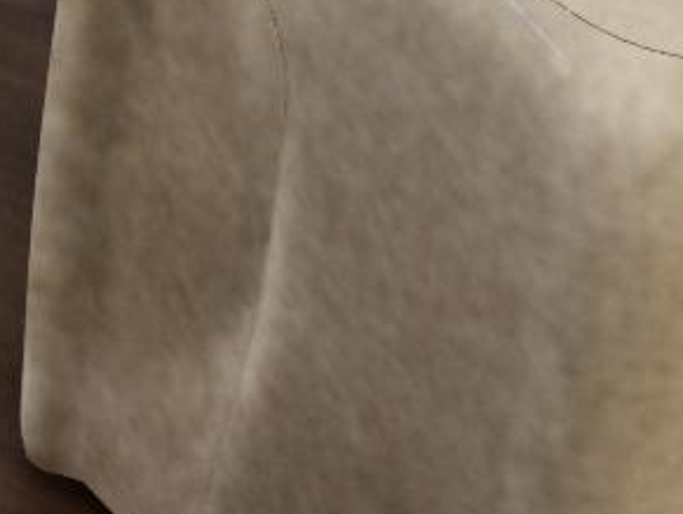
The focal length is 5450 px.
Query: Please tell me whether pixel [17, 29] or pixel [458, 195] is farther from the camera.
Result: pixel [17, 29]
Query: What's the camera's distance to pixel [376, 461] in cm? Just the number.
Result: 55.2
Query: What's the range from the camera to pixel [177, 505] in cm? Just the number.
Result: 59.5
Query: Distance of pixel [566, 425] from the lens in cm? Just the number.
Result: 52.6
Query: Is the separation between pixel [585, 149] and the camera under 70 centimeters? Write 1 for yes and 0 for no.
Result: 1
